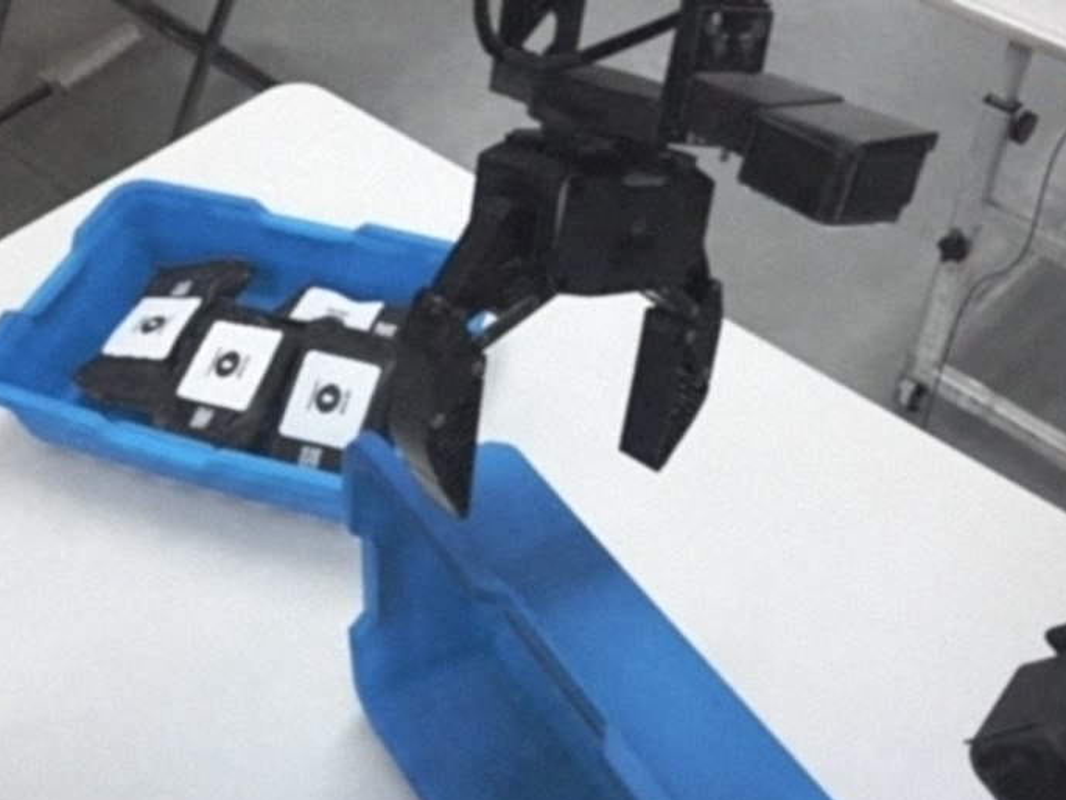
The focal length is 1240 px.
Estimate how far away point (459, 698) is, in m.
0.721
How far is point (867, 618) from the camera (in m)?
0.775
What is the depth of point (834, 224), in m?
0.374
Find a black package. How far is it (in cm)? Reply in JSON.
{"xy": [119, 372], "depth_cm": 88.6}
